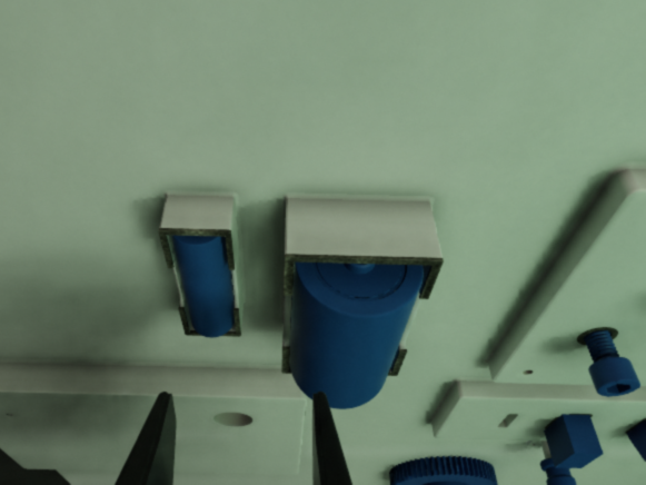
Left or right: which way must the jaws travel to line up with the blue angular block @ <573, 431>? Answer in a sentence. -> From the hand's current position, the blue angular block @ <573, 431> is to the right.
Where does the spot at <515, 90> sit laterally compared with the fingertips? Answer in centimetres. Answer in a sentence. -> Laterally, the spot at <515, 90> lies away from the gripper tips by 6.1 centimetres right.
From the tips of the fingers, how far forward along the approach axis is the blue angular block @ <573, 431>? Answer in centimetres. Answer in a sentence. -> The approach-axis offset between the TCP and the blue angular block @ <573, 431> is 6.0 centimetres.
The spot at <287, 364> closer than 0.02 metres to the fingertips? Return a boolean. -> false
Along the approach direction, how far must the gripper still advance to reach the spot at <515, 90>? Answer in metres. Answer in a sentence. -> Moving straight along its axis, the tool tip reaches the level of the spot at <515, 90> after 0.024 metres.
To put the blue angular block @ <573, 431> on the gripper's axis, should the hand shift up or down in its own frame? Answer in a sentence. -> In the gripper's frame, pointing straight at the blue angular block @ <573, 431> requires the gripper to move down.
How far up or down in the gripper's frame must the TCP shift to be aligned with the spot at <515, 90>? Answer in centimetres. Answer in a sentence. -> In the gripper frame, the vertical correction needed to align with the spot at <515, 90> is 7.3 centimetres up.
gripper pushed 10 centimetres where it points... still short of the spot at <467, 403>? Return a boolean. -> false
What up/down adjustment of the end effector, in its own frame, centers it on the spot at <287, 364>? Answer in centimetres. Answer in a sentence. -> In the tool frame, the vertical correction needed to align with the spot at <287, 364> is 2.1 centimetres down.
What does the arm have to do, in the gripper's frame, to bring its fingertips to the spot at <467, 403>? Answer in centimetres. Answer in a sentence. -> In the gripper frame, the offset from the fingertips to the spot at <467, 403> is 8.7 centimetres right, 7.4 centimetres down and 6.4 centimetres forward.
